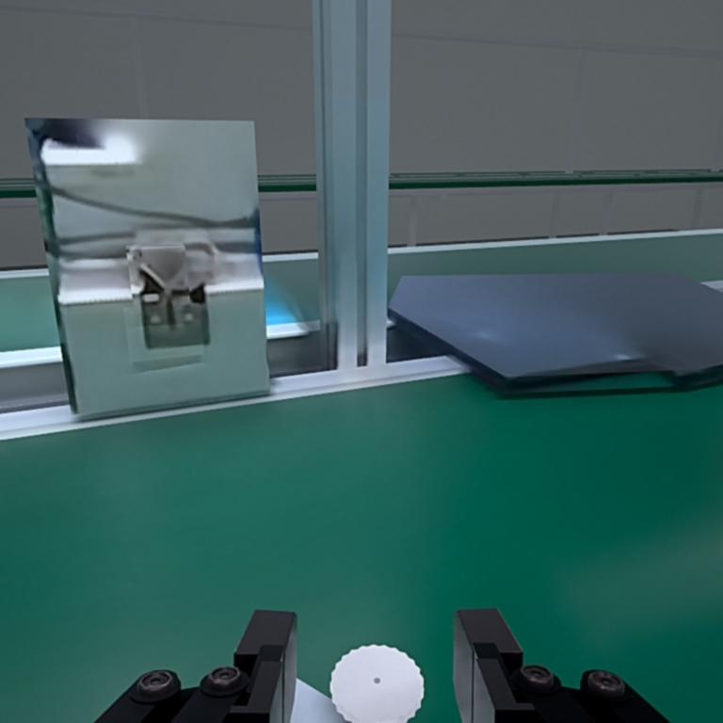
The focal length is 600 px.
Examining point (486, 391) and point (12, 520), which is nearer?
point (12, 520)

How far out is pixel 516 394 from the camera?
41.7 centimetres

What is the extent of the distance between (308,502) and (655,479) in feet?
0.586

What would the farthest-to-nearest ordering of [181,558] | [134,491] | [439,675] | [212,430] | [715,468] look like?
[212,430]
[715,468]
[134,491]
[181,558]
[439,675]

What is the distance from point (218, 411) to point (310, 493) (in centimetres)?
12.0

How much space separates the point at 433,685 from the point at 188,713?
0.423 ft

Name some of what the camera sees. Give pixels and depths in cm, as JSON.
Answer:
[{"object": "white disc", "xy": [396, 682], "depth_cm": 13.1}]

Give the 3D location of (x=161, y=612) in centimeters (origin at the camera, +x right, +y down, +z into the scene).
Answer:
(-7.3, 9.2, 22.0)

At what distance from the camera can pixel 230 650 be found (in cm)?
20.3

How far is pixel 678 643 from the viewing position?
206 mm

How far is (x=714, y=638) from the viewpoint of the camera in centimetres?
20.8

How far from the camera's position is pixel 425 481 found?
1.008 feet

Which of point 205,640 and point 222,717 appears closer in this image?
point 222,717

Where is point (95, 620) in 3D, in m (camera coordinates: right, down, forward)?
(-0.096, 0.094, 0.216)

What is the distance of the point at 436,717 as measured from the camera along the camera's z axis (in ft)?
0.587

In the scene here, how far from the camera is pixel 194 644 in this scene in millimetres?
206

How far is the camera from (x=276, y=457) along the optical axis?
0.332 meters

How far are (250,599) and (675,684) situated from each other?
0.147m
